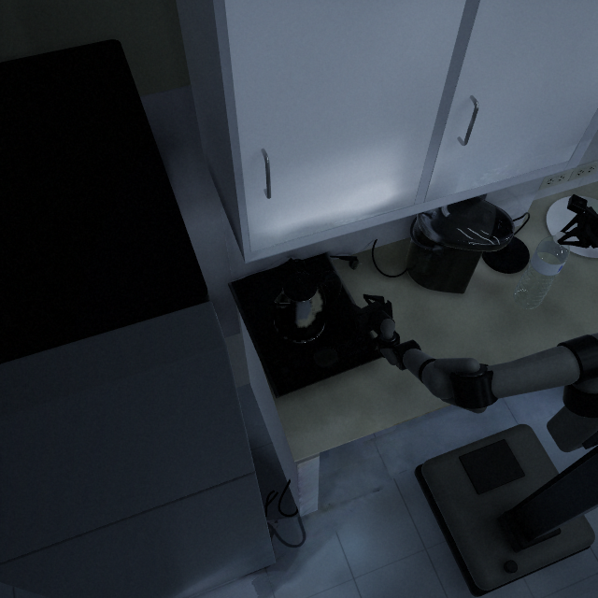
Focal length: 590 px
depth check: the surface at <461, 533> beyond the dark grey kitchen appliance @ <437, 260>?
Yes.
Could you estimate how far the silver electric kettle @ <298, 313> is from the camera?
1.64 metres.
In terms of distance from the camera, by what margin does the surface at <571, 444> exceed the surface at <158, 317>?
0.72 metres.
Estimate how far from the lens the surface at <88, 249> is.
0.84 metres.
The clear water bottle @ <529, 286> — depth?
1.80 metres.
